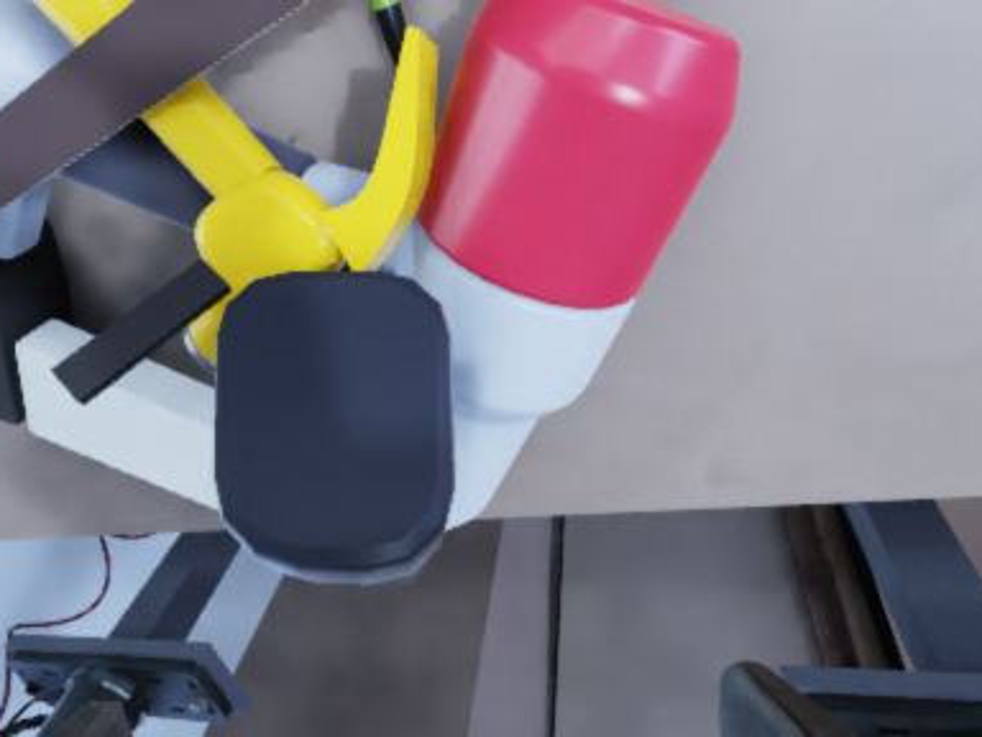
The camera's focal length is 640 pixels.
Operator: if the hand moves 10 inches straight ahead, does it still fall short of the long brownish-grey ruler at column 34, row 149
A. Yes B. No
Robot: B.
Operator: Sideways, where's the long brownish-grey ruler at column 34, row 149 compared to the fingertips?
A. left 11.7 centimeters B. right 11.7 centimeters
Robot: A.
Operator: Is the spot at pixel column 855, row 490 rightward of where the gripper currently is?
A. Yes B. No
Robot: A.
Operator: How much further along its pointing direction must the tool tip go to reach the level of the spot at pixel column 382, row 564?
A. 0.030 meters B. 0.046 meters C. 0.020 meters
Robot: B.
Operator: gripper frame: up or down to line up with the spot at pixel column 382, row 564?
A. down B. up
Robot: A.
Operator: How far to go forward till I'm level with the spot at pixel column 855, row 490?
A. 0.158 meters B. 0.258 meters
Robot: A.
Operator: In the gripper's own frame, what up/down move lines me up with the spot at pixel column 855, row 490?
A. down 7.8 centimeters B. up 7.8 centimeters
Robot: A.
